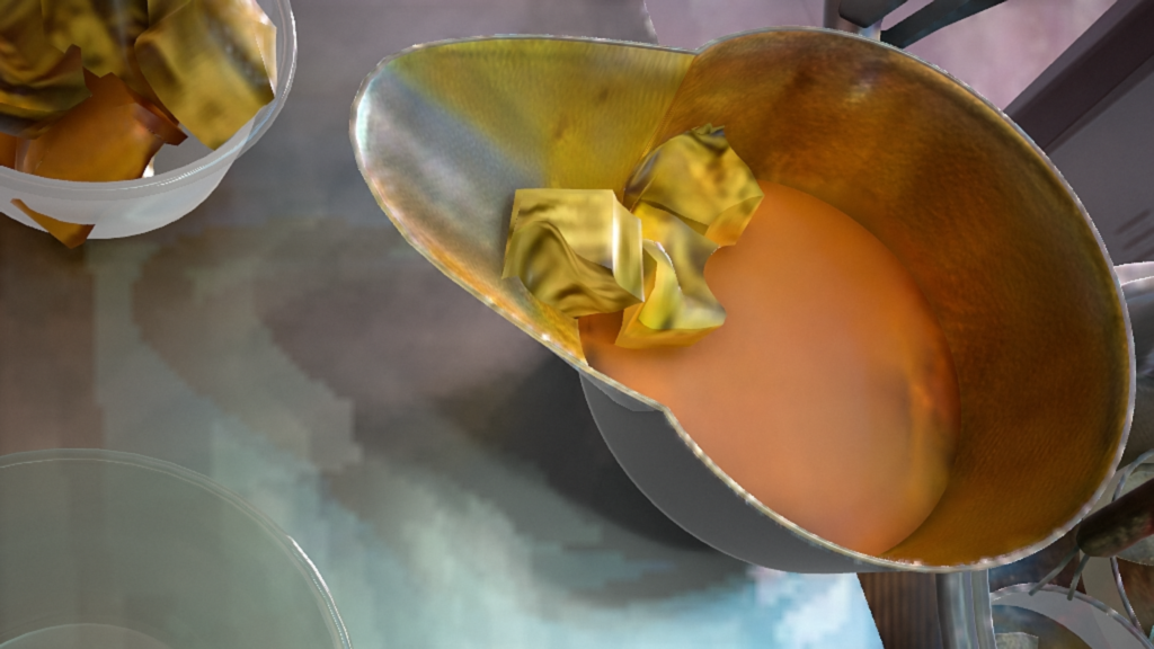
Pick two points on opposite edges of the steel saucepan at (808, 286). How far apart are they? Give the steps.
True size ≈ 24.2 cm
Edge pixels: (575, 36), (1049, 544)
Size in the image = √((1049 - 575)² + (544 - 36)²) = 695 px
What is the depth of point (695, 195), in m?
0.459
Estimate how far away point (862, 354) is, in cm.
49.4
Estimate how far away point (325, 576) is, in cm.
43.0
